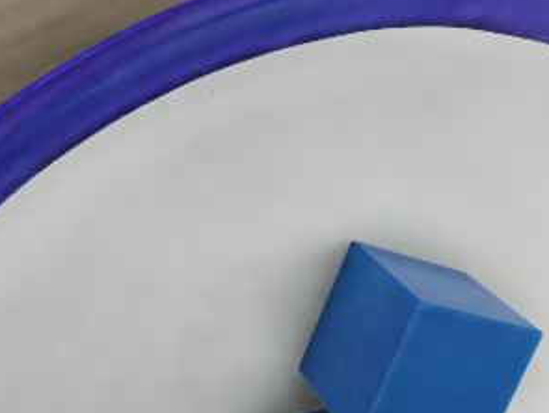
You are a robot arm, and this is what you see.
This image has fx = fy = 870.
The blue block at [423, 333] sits 96 millimeters from the camera.
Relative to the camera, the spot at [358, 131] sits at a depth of 104 millimeters.
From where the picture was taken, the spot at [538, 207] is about 118 millimeters away.
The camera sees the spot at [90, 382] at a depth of 104 millimeters.
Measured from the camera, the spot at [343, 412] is 102 millimeters away.
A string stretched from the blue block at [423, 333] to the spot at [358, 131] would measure 25 millimeters.
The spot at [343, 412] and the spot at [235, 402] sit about 19 millimeters from each other.
